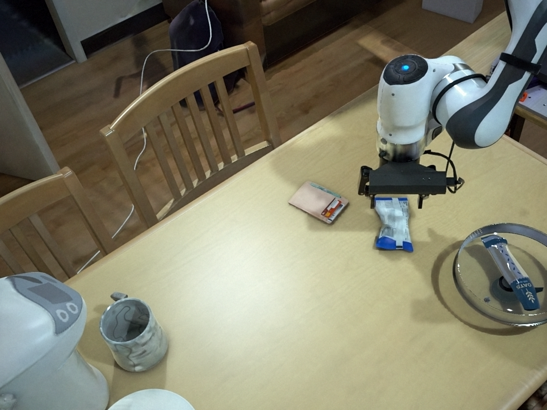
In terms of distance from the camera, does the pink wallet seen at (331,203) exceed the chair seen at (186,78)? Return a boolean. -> False
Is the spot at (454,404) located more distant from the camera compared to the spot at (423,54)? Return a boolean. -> False
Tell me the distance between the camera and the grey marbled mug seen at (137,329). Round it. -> 1.2 m or so.
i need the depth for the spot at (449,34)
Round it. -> It's 3.0 m away.
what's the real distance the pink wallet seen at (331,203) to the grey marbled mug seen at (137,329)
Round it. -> Somewhere around 0.5 m.
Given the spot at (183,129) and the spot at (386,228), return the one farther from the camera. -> The spot at (183,129) is farther.
